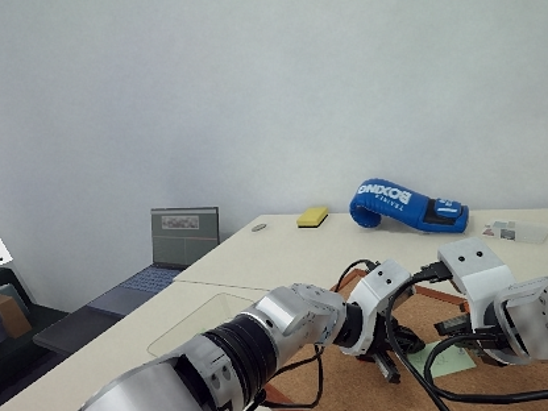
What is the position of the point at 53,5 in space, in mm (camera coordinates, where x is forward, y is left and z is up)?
(1308, 795, 739)

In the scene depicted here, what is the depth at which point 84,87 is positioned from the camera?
139.9 centimetres

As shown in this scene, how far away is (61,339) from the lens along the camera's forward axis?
1053 millimetres

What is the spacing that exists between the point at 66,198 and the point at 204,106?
1.159 metres

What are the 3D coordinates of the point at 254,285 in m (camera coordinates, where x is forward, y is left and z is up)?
(0.703, 0.035, -0.175)

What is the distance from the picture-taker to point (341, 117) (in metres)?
0.858

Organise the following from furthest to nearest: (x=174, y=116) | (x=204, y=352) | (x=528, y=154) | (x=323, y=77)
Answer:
(x=174, y=116)
(x=323, y=77)
(x=528, y=154)
(x=204, y=352)

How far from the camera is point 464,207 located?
2.239 feet

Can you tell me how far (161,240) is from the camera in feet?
4.408

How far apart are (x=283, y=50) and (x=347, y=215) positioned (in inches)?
19.73

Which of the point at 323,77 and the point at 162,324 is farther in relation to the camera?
the point at 323,77

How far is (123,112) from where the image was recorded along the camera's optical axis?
133.6 centimetres

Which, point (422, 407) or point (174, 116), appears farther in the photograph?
point (174, 116)

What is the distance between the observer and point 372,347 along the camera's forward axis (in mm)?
342

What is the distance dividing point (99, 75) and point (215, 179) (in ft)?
2.003

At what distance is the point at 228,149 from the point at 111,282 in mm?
1308

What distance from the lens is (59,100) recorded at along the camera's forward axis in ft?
5.002
